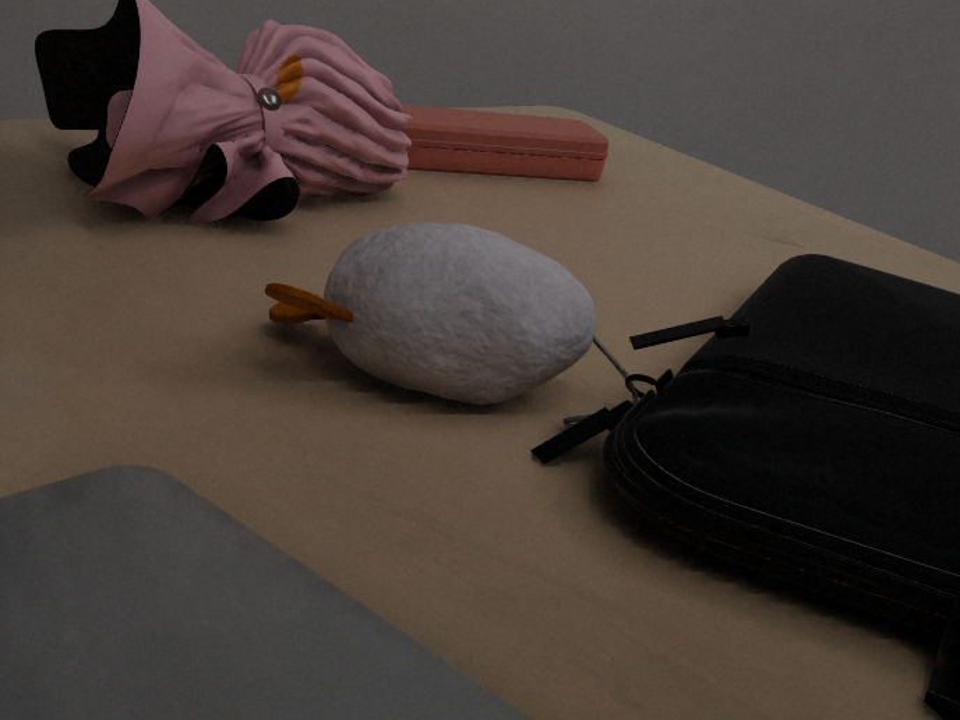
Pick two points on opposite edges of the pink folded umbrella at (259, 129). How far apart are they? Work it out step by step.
Real span ≈ 18.2 cm
Edge pixels: (40, 74), (407, 166)
Span in the image = √((407 − 40)² + (166 − 74)²) = 378 px
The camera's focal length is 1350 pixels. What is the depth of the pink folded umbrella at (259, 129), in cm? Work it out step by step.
Distance = focal length × real span ÷ span in the image = 1350 × 18.2 ÷ 378 = 65.0 cm
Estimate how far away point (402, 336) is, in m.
0.45
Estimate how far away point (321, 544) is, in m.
0.38
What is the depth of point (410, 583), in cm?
36.7
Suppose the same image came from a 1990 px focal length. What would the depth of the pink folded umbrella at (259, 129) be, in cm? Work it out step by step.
Distance = focal length × real span ÷ span in the image = 1990 × 18.2 ÷ 378 = 95.8 cm
